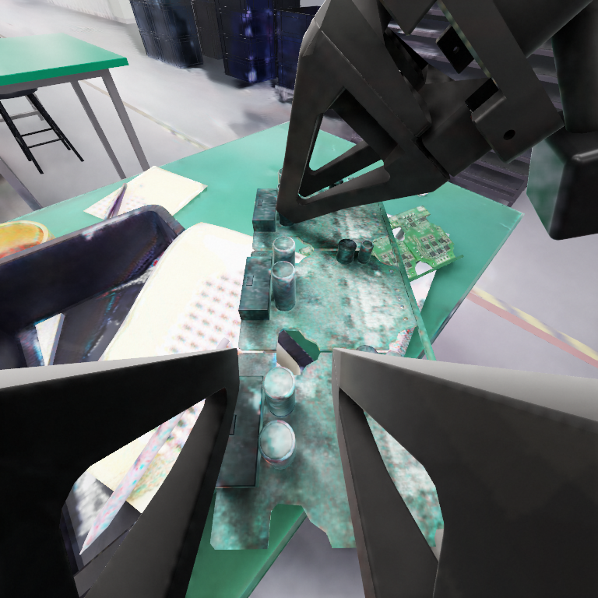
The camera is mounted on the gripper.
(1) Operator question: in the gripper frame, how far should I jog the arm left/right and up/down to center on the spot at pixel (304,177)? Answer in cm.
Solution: 0.7 cm to the right / 7.5 cm up
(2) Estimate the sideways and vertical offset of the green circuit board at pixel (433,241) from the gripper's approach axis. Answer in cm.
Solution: 16.3 cm to the right / 3.4 cm up
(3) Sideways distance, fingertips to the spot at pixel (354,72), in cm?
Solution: 2.1 cm to the right
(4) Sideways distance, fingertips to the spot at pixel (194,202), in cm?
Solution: 15.2 cm to the left
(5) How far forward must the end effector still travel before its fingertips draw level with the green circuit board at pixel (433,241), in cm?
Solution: ~24.0 cm
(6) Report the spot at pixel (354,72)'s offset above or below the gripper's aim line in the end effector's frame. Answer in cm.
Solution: 8.8 cm up
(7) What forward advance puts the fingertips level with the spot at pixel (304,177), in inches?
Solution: ~3.6 in
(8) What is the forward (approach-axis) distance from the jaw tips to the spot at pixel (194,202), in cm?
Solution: ~33.8 cm
